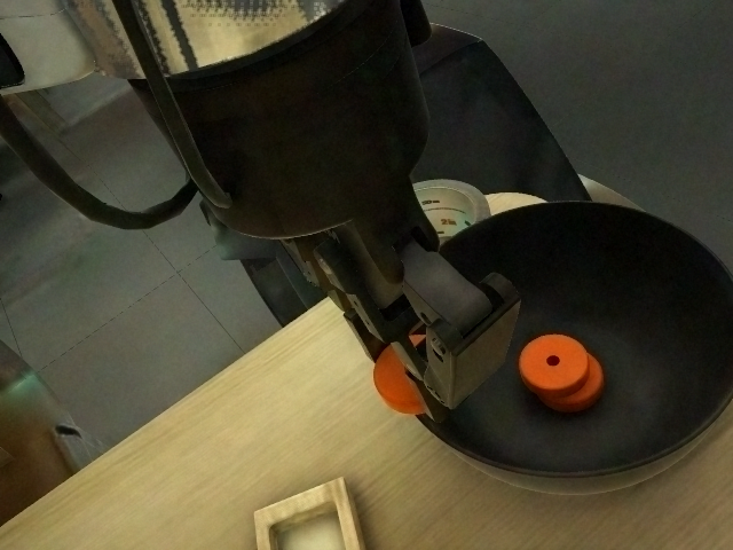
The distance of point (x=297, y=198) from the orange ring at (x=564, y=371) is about 0.225 m.
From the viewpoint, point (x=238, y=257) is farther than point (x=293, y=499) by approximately 0.399 m.
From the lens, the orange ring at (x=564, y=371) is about 0.335 m away.
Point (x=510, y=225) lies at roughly 0.376 m from the camera.
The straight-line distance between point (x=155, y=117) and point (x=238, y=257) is 0.594 m.
